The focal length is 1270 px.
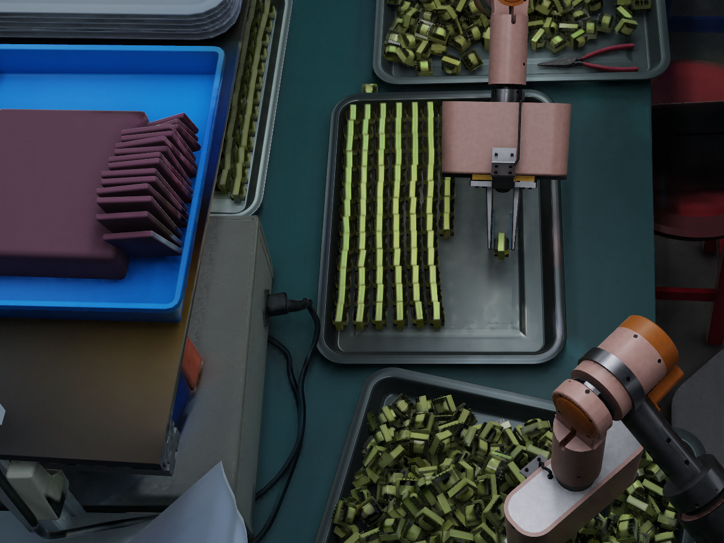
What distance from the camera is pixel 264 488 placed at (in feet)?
4.63

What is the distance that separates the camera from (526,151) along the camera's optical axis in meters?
1.45

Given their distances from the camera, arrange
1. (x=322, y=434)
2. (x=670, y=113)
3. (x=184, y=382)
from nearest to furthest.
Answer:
(x=184, y=382), (x=322, y=434), (x=670, y=113)

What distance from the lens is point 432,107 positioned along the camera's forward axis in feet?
5.37

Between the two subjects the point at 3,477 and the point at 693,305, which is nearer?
the point at 3,477

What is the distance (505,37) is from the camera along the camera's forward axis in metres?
1.44

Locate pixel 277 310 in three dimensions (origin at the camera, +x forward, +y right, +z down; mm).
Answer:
(1474, -98, 45)

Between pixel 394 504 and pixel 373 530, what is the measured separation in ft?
0.11

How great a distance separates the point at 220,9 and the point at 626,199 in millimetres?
605

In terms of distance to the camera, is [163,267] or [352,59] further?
[352,59]

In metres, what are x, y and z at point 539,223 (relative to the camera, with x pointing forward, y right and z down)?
(1.562, 0.219, -0.060)

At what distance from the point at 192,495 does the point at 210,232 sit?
340 millimetres

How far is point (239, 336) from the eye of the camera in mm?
1364

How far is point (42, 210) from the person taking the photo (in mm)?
1113

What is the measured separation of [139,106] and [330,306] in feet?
1.30

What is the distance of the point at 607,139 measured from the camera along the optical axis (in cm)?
161.8

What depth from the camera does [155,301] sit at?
1.11 m
